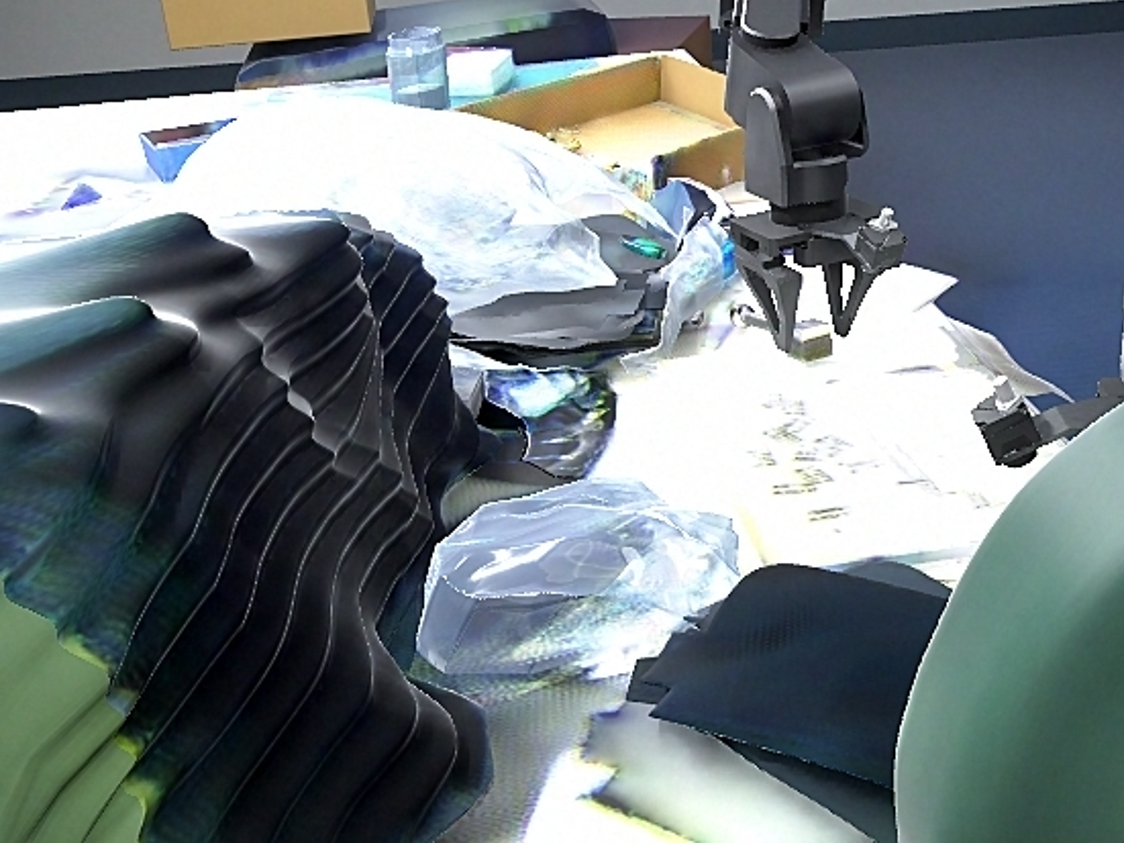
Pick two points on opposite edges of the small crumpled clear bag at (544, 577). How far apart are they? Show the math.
Physical span ≈ 17.9 cm
Endpoints: (424, 592), (738, 553)
Span in the image = sqrt((738 - 424)^2 + (592 - 553)^2) = 316 px
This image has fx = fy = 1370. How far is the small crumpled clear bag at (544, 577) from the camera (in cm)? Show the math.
Distance from the camera = focal length * physical span / span in the image = 1370 * 17.9 / 316 = 77.6 cm
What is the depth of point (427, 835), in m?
0.604
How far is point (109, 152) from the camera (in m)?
1.898
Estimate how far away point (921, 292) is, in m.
1.190
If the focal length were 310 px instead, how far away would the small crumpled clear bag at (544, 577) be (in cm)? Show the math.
Distance from the camera = focal length * physical span / span in the image = 310 * 17.9 / 316 = 17.6 cm
